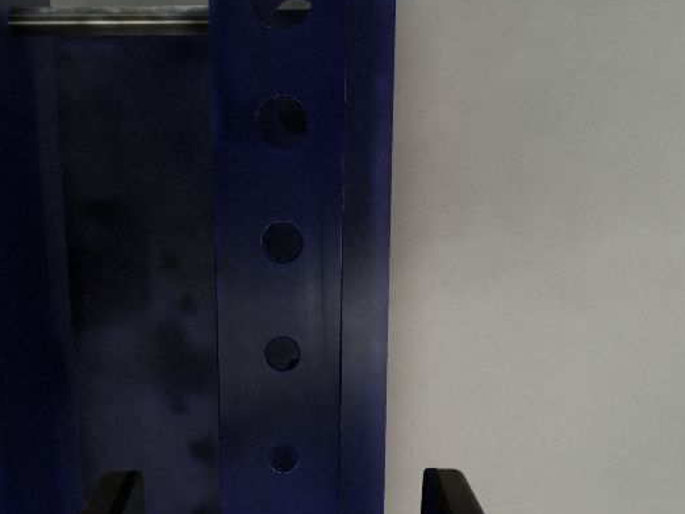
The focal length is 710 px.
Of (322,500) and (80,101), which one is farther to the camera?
(80,101)

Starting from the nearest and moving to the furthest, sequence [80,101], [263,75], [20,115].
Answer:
[263,75], [20,115], [80,101]

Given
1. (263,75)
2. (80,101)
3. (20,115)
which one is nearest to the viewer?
(263,75)

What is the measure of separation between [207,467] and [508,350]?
10.1 centimetres

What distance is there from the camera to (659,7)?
209 mm

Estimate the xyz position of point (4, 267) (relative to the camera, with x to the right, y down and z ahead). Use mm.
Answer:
(-69, 2, 141)

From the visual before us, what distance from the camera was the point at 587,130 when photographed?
0.701ft

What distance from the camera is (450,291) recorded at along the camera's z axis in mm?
219

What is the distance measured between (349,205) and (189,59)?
0.214 feet

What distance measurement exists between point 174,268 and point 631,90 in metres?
0.14

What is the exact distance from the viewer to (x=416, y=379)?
8.79 inches

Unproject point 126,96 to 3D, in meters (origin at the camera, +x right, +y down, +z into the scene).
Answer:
(-0.062, -0.046, 0.202)

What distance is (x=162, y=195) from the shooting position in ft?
0.68

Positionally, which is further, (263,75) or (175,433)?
(175,433)

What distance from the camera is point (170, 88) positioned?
202 millimetres

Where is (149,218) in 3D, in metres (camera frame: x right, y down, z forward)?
(-0.057, -0.011, 0.208)

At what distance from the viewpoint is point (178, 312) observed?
0.700 feet

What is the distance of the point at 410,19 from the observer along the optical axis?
0.20 m

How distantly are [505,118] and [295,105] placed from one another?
0.06 meters

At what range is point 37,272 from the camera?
0.16 metres

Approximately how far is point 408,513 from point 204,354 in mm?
84

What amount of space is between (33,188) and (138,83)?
2.27 inches

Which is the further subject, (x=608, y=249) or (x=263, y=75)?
(x=608, y=249)
